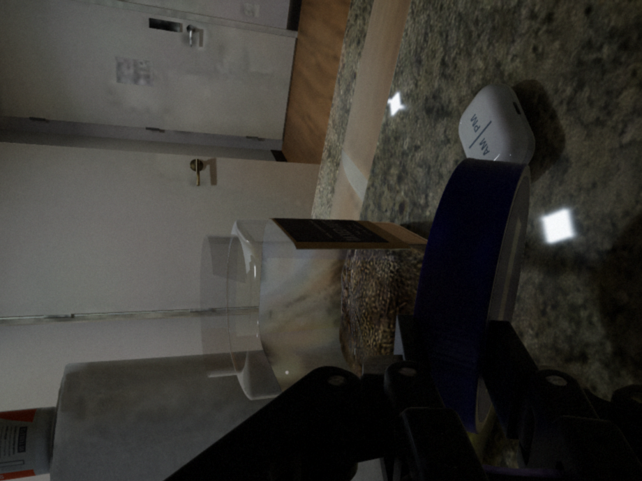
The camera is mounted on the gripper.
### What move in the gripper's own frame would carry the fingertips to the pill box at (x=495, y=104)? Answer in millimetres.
42 millimeters to the right, 81 millimeters up, 146 millimeters forward

